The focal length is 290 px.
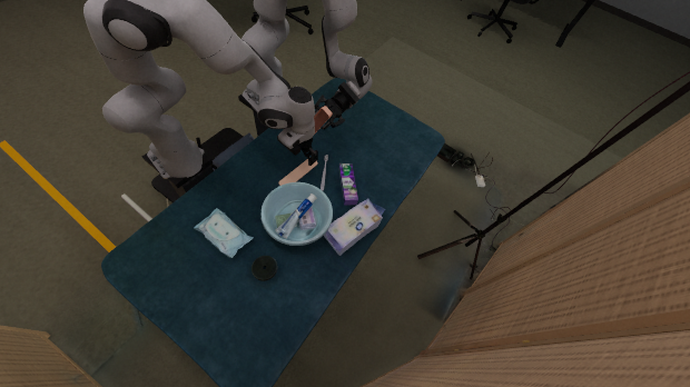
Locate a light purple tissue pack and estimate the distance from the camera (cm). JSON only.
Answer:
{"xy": [338, 232], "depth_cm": 105.8}

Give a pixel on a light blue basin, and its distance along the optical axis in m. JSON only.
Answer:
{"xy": [287, 197], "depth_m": 1.169}

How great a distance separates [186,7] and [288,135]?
0.439 m

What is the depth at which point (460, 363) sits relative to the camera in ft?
3.247

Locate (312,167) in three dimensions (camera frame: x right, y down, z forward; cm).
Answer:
(-14.6, -11.4, 128.7)

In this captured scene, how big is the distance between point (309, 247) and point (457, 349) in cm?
77.1

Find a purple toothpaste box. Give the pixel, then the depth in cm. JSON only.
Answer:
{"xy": [348, 175], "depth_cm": 124.6}

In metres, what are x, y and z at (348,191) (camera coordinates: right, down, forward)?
(0.014, -0.006, 1.203)

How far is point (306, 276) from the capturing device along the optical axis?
1043 mm

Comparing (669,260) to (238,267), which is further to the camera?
(238,267)

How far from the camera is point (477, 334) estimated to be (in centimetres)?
119.1

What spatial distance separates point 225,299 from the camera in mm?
970

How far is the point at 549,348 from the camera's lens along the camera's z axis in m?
0.706

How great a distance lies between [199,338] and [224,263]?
241 mm

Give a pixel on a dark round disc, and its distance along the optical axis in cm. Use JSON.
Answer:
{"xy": [267, 259], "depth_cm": 103.8}

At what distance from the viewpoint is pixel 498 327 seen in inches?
42.78

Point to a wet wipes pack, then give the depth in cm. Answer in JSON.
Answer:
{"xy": [227, 235], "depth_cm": 102.8}

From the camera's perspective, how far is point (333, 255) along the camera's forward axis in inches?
43.18

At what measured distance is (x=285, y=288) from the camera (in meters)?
1.012

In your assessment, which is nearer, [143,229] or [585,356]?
[585,356]

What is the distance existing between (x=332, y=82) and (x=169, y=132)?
899 millimetres

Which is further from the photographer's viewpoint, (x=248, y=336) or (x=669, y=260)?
(x=248, y=336)

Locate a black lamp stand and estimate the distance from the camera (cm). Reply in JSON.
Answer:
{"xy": [656, 110], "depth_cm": 90.5}
